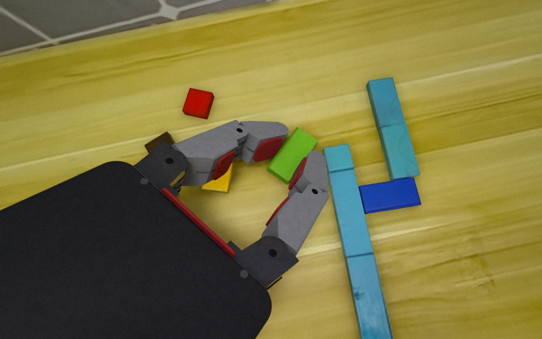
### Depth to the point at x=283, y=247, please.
approximately 20.5 cm

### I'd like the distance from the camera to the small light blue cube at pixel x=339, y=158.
approximately 31.7 cm

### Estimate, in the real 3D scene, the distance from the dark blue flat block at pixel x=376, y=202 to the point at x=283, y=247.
approximately 14.3 cm

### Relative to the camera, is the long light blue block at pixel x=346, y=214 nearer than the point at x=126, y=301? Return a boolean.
false

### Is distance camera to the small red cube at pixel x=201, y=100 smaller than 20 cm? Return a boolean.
false

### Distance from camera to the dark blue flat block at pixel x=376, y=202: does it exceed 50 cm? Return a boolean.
false

